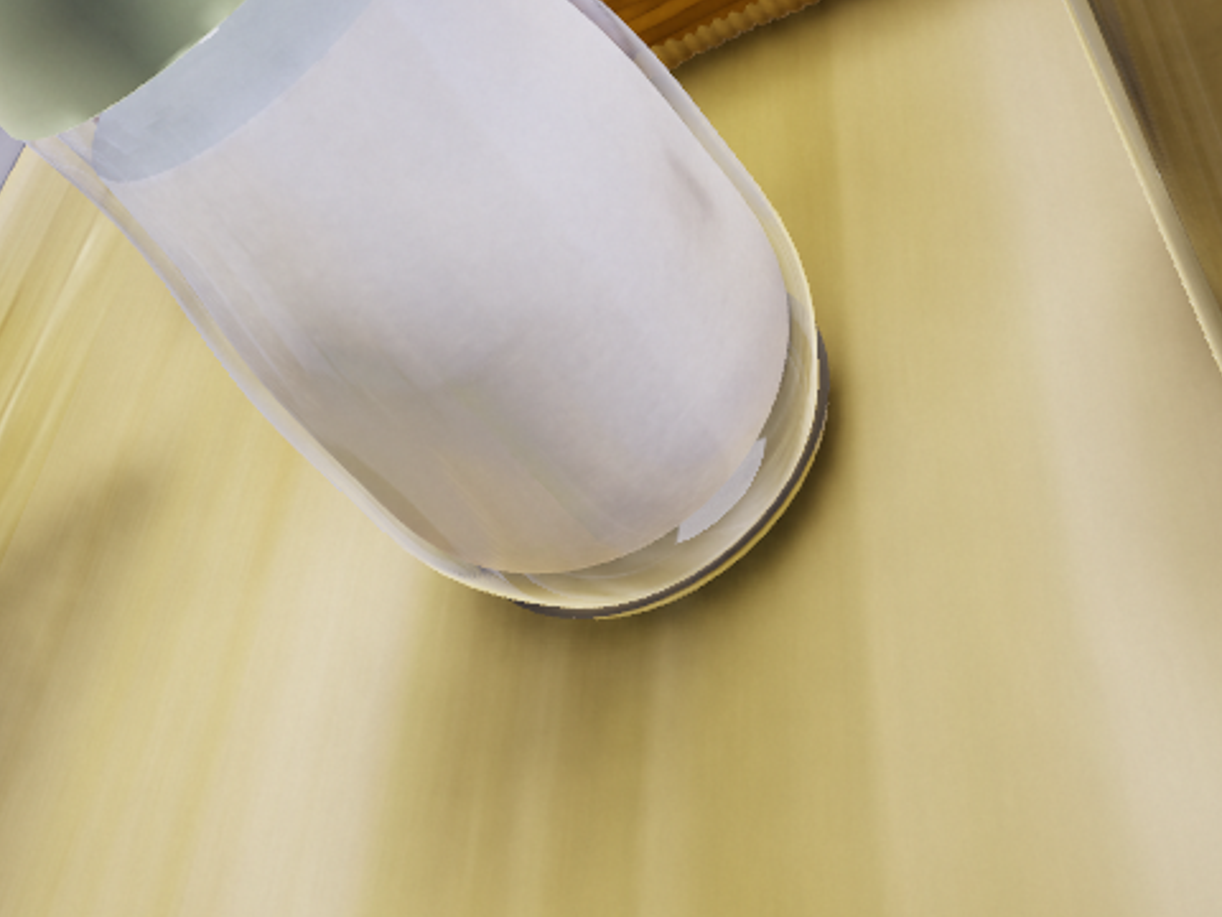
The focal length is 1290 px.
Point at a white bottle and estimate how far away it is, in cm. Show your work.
Pixel: (658, 340)
Endpoints: (287, 439), (672, 75)
Span in the image = √((672 - 287)² + (439 - 75)²) = 530 px
Physical span ≈ 5.4 cm
Depth = focal length · physical span / span in the image = 1290 · 5.4 / 530 = 13.1 cm
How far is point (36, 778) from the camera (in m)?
0.21
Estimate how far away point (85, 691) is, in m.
0.22
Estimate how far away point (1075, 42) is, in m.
0.17
